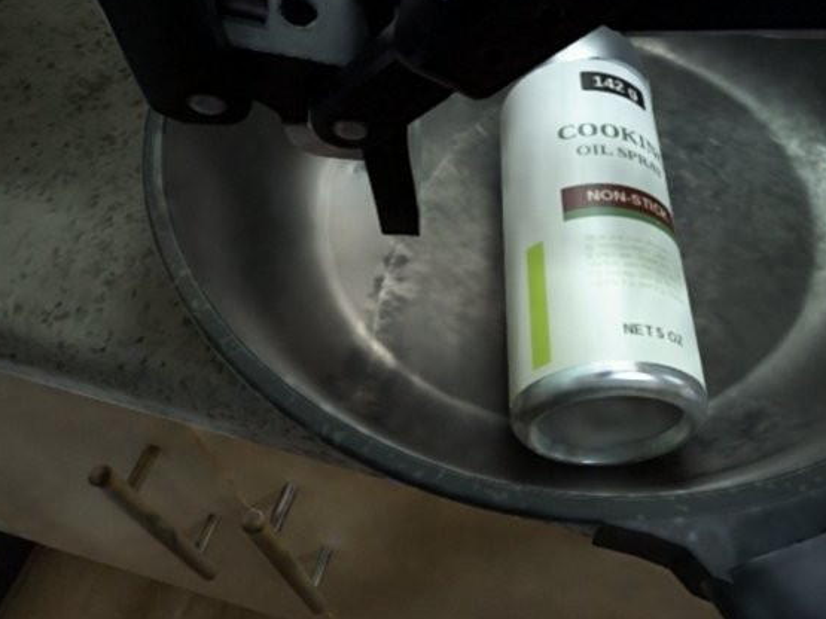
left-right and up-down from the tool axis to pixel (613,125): Right: 1 cm; up: 6 cm
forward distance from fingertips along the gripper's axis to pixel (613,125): 6 cm
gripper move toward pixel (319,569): Left: 14 cm; down: 7 cm; forward: 41 cm
